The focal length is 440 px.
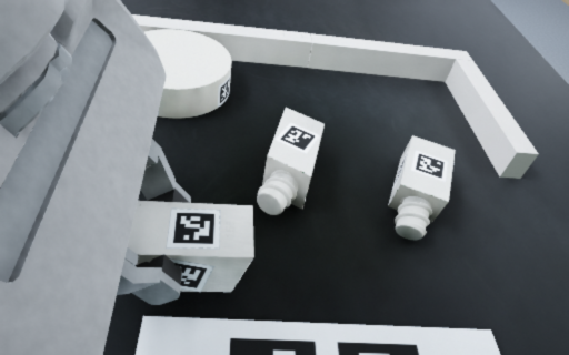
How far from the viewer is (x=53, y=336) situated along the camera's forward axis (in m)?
0.128

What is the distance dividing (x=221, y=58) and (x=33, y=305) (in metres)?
0.301

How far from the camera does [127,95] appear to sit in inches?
8.34

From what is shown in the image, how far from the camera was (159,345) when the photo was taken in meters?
0.233

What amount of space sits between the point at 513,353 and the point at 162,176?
0.230 meters

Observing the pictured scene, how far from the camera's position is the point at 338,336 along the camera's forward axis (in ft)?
0.826

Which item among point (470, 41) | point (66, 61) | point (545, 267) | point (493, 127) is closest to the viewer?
point (66, 61)

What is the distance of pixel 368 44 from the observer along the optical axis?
1.494 feet

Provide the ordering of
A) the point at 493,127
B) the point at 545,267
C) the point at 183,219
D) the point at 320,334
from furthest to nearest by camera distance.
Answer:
1. the point at 493,127
2. the point at 545,267
3. the point at 320,334
4. the point at 183,219

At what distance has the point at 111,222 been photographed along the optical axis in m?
0.169

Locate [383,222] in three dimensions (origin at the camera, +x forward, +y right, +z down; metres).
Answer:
(0.321, 0.073, 0.033)

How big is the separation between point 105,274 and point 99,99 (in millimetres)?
79

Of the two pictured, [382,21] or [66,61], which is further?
[382,21]

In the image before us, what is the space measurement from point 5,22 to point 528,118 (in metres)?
0.470

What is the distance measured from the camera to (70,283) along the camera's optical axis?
0.141 meters

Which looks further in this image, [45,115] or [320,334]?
[320,334]

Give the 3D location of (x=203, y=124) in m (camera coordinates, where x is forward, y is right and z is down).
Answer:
(0.369, -0.068, -0.045)

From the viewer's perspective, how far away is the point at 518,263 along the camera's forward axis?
0.312 m

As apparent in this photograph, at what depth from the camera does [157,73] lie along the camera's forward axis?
0.248 m

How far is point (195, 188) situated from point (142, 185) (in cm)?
7.8

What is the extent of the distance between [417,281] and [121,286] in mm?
190

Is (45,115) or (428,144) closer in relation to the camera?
(45,115)

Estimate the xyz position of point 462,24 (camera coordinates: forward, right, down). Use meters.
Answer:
(0.606, 0.247, -0.212)
